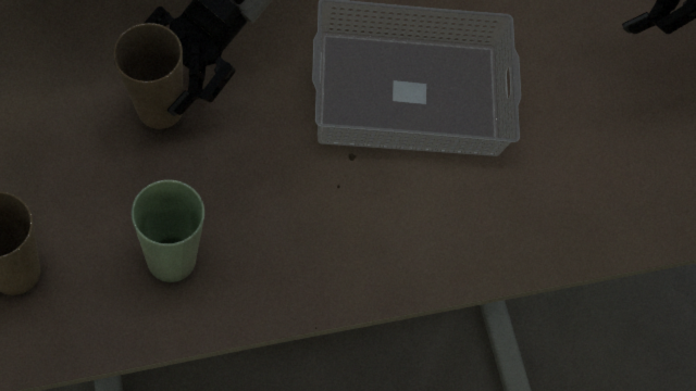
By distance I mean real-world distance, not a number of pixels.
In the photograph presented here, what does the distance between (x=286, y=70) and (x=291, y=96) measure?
1.76 inches

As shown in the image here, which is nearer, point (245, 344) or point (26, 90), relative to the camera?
point (245, 344)

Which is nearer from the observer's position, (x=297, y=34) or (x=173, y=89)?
(x=173, y=89)

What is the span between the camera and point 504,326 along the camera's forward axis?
2436 mm

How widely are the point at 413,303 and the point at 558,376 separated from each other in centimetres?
106.2

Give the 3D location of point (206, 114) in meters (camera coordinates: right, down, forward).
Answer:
(-0.204, -0.116, 1.570)

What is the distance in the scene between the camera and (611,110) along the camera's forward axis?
1.655 m

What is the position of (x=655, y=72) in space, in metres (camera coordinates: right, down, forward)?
(0.476, -0.191, 1.694)

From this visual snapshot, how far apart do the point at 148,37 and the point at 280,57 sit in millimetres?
247

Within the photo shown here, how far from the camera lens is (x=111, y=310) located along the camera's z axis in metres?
1.432

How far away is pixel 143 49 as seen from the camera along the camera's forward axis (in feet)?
4.784

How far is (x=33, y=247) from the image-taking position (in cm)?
133.6

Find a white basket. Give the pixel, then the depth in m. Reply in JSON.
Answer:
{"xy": [367, 103], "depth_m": 1.607}

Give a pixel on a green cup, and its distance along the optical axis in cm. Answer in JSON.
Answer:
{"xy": [176, 217], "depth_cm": 142.7}

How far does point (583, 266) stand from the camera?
1540mm

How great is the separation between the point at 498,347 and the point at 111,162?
3.852 ft

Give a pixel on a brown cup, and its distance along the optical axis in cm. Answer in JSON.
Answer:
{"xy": [154, 59], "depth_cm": 148.5}

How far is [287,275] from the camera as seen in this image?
1.482m

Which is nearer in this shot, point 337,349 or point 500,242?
point 500,242

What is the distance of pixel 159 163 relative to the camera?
5.016ft
